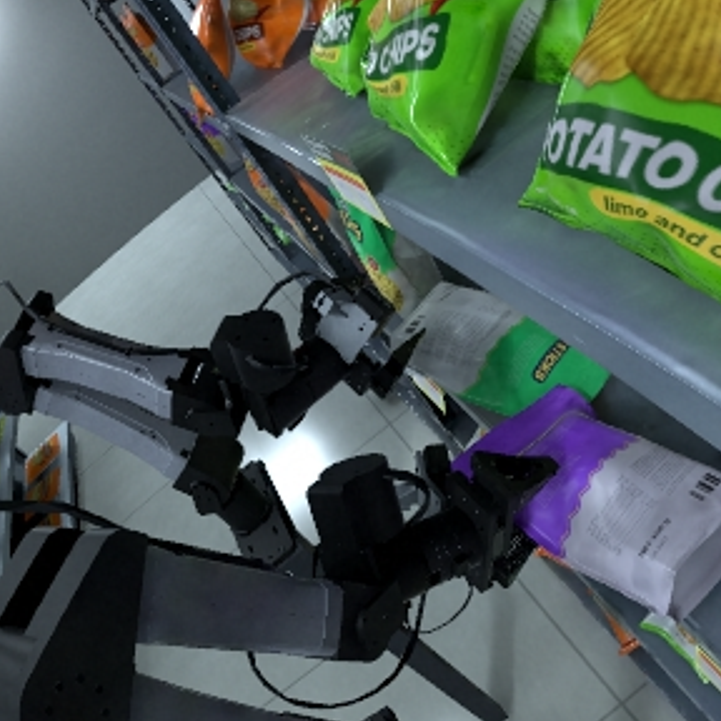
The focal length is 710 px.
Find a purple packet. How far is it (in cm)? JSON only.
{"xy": [697, 524], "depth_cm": 53.2}
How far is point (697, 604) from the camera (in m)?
0.566
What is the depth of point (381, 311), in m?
0.672
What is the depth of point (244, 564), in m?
0.439
